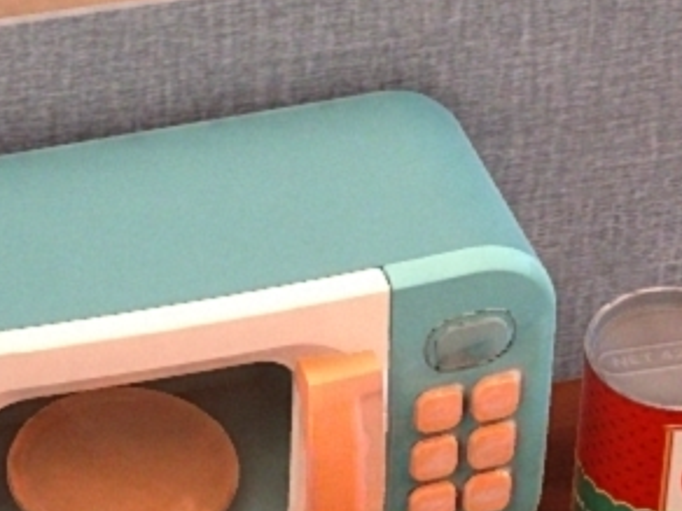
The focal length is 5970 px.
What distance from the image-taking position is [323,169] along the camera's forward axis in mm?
2067

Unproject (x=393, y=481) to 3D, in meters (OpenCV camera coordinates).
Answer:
(0.018, 0.079, 2.083)

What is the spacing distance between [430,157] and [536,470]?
0.395 feet

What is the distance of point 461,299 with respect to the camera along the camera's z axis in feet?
6.69

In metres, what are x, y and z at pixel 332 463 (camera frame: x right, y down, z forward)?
(-0.003, 0.071, 2.043)

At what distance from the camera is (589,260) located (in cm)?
219.2

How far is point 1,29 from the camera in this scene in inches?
80.47

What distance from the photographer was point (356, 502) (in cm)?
205.9

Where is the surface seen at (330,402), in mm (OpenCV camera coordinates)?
(-4, 50, 2030)

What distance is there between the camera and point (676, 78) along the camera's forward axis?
2145mm

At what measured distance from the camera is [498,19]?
6.900 ft

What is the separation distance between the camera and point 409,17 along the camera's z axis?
209.1 cm

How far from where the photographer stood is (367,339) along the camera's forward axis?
6.675ft

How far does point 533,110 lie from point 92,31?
176 mm
